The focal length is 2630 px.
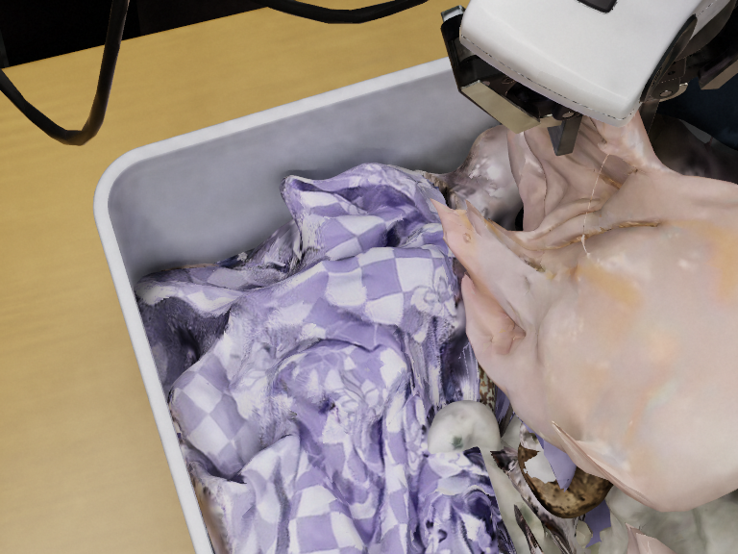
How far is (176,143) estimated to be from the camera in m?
1.101

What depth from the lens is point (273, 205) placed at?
118.1 cm

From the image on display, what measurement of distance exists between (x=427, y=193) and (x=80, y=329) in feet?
0.648

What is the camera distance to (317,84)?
129.1 centimetres

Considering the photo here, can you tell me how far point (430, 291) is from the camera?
1092 mm

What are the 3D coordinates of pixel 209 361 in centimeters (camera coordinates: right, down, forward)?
(-6.8, 3.6, 113.4)

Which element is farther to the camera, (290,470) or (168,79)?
(168,79)

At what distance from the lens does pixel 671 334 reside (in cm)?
101.8

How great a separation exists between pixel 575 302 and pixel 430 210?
12.0 centimetres

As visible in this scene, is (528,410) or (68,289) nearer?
(528,410)

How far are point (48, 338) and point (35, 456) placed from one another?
0.191 feet

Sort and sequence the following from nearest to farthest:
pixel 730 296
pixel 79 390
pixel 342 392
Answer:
pixel 730 296 → pixel 342 392 → pixel 79 390

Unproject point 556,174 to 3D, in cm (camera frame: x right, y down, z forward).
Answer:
(7.9, -4.3, 110.1)

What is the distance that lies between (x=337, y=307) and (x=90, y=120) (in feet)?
0.792

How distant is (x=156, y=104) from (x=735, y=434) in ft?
1.341

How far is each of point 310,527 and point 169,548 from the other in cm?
14.0

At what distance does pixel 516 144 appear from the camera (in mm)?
1129

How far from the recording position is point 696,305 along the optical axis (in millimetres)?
1016

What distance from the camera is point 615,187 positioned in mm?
1067

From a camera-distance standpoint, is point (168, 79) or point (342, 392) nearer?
point (342, 392)

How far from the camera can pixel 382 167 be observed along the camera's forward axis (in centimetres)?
113.5

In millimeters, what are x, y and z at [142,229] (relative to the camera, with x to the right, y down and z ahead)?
(-99, -21, 1158)

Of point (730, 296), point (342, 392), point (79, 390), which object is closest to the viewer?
point (730, 296)
